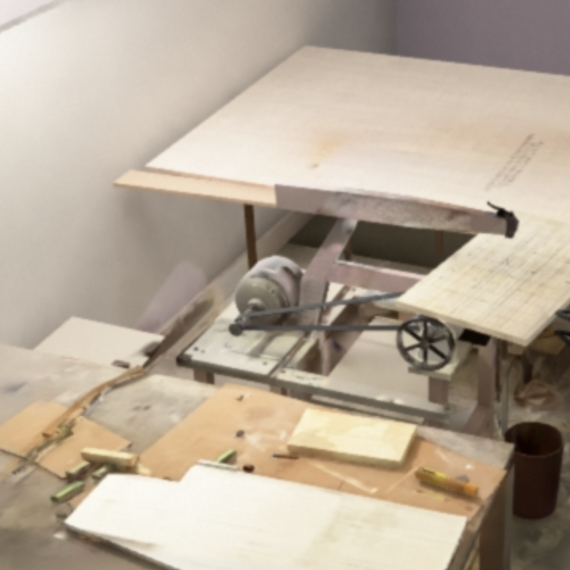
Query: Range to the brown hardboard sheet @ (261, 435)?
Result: 2.75 m
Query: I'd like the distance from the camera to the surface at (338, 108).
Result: 4.40 m
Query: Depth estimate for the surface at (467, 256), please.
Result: 3.17 m
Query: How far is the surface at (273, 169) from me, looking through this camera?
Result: 3.98 m
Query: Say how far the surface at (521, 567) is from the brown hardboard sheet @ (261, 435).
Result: 1.05 m
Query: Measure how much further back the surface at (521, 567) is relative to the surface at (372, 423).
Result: 0.67 m
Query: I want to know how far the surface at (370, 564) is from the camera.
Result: 2.36 m
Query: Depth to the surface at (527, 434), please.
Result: 3.62 m
